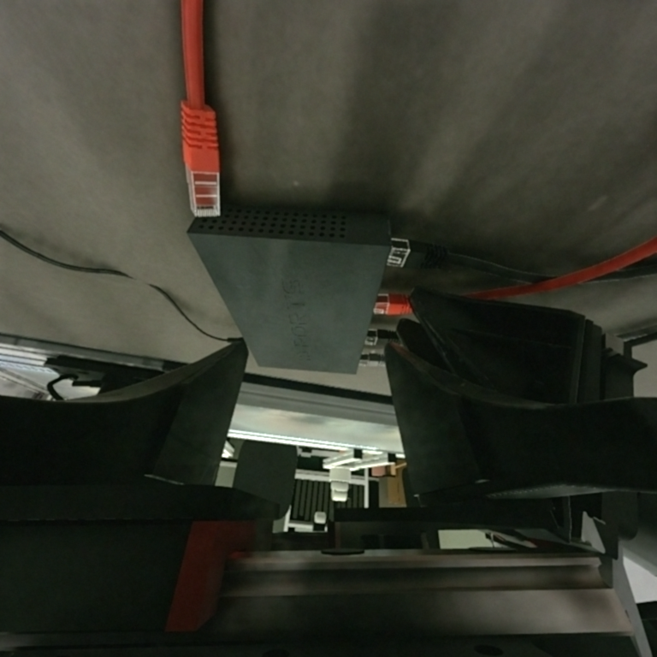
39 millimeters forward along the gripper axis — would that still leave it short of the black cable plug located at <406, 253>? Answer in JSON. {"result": false}
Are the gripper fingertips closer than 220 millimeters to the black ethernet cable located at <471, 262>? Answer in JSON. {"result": true}
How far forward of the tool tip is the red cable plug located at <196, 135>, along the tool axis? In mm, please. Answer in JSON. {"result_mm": 38}
